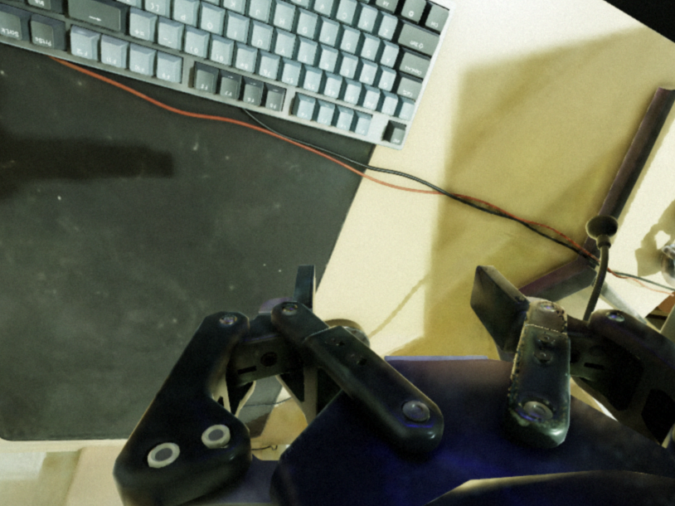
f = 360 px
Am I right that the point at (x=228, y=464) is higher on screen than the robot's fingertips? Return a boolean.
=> false
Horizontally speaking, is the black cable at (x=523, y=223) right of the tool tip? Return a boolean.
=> true
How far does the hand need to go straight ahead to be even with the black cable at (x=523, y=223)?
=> 0.33 m
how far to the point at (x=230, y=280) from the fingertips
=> 0.35 m
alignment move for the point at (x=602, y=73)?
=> 0.28 m to the right; 0.11 m up
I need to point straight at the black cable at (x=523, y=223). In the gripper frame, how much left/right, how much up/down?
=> 0.25 m to the right; 0.08 m down
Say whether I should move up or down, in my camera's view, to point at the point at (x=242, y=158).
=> up
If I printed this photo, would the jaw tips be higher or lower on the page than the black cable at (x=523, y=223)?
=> lower
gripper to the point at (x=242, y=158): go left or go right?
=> left
